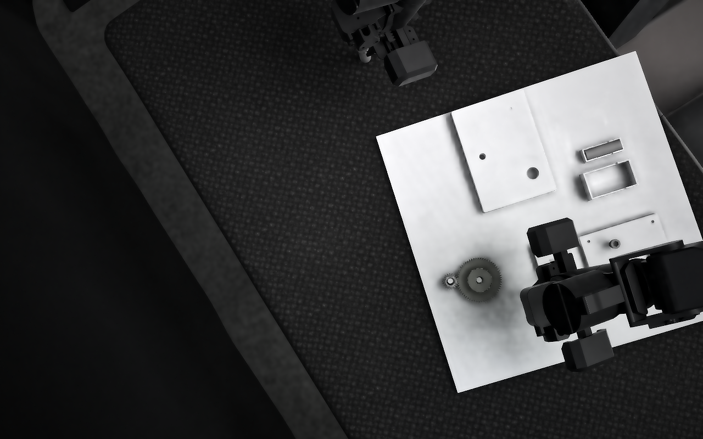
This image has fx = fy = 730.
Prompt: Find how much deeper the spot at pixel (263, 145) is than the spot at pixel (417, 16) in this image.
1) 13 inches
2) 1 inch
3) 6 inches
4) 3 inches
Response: 3)

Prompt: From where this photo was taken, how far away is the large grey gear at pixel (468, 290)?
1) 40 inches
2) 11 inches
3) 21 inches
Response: 1)

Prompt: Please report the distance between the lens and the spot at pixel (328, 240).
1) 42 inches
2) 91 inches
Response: 1)

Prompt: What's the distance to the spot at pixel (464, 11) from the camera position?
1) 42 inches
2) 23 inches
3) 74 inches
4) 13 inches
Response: 1)

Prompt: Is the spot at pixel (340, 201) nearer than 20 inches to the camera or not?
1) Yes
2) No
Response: 2)

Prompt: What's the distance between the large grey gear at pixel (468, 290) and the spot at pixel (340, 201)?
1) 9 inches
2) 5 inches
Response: 1)

